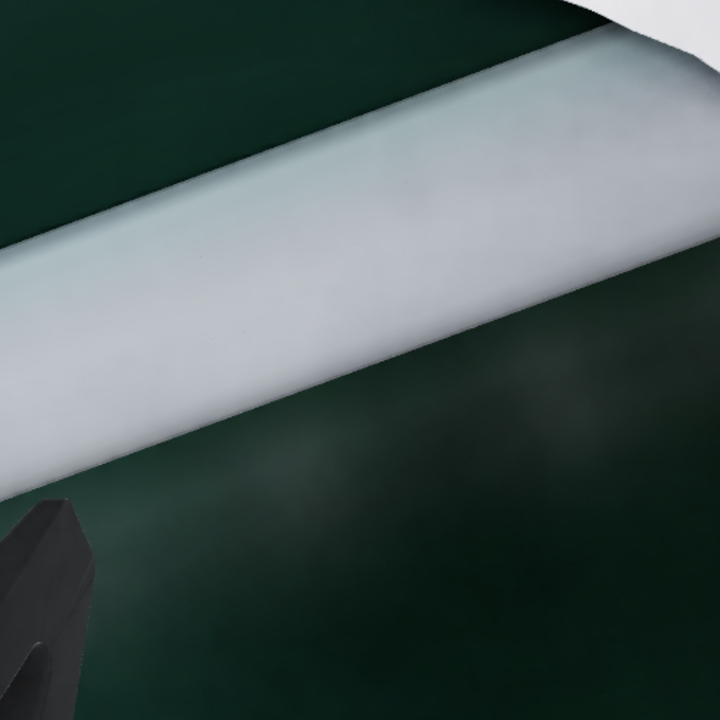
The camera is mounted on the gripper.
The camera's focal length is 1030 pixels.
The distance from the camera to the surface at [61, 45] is 19.8 centimetres.
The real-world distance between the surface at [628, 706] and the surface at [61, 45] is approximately 16.3 centimetres.
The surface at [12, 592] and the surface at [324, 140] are 10.2 centimetres apart.
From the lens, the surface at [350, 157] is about 18.3 centimetres away.
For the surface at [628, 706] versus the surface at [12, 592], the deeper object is the surface at [628, 706].
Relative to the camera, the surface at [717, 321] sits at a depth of 18.1 centimetres.
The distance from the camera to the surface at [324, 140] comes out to 18.3 centimetres.
